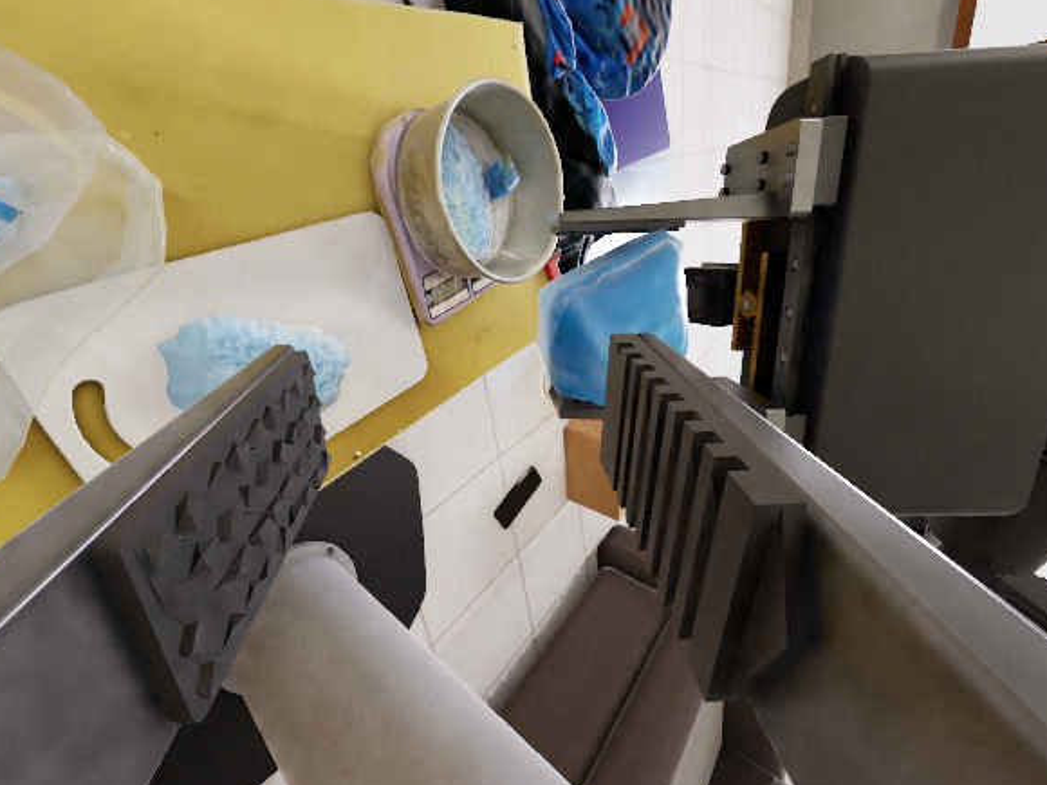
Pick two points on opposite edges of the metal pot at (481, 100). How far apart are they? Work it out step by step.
Physical size ≈ 18.2 cm
Edge pixels: (481, 75), (481, 277)
Size in pixels = 277 − 75 = 202 px
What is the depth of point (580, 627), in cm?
122.1
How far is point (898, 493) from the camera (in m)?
0.140
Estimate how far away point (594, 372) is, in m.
0.118
